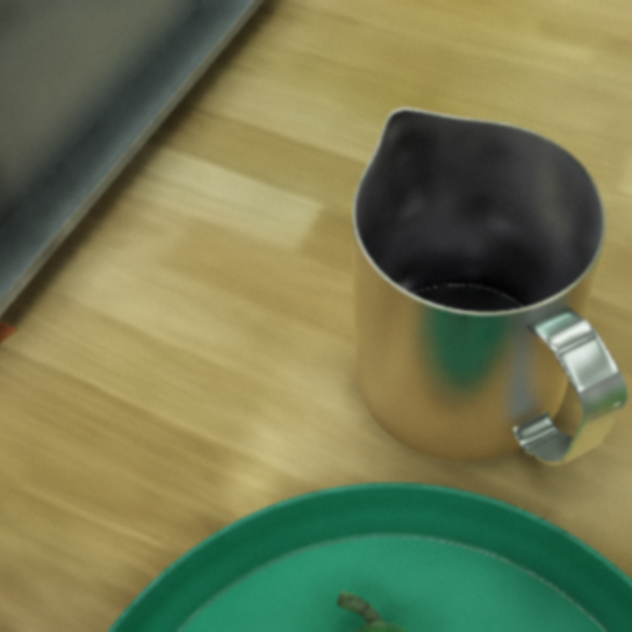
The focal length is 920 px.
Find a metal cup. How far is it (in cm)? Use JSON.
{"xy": [494, 250], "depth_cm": 32.2}
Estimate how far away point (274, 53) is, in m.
0.418
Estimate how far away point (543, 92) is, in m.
0.400
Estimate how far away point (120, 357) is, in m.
0.331
